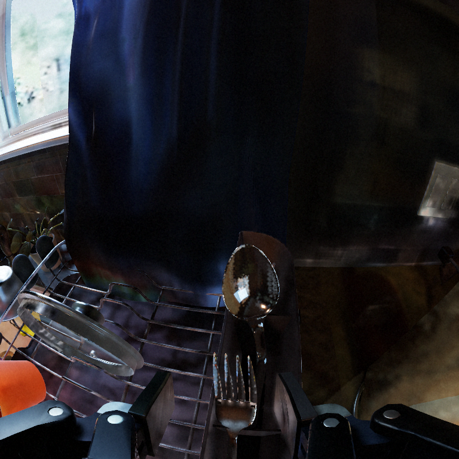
**How much do I need to move up or down, in my own frame, to center the gripper on the metal fork at [229, 409]? Say it as you would aloud.**
four centimetres down

**Which way is the glass pot lid at [67, 334] from the fingertips, left or right, and how far? Say it as you would aloud.**
twenty centimetres to the left

**Alignment to pixel [300, 280], two components please: lateral and vertical. Say it as you would aloud.**
thirteen centimetres to the right; three centimetres up

